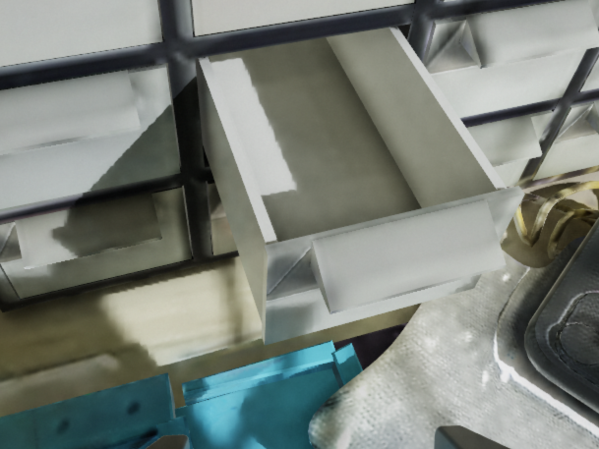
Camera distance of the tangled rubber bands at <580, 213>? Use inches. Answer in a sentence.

The distance between the lens and the tangled rubber bands at <580, 213> is 8 in.

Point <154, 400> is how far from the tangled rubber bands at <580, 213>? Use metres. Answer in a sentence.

Between the tangled rubber bands at <580, 213> and point <154, 400>, the distance is 0.13 m.

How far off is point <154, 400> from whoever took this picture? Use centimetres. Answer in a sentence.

The distance between the lens and point <154, 400> is 14 cm.

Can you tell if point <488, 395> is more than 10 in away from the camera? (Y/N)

N.

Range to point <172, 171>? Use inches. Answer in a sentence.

The estimated depth of point <172, 171> from the camera is 6 in.

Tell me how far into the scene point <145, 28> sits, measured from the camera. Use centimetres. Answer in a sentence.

Point <145, 28> lies at roughly 11 cm from the camera.

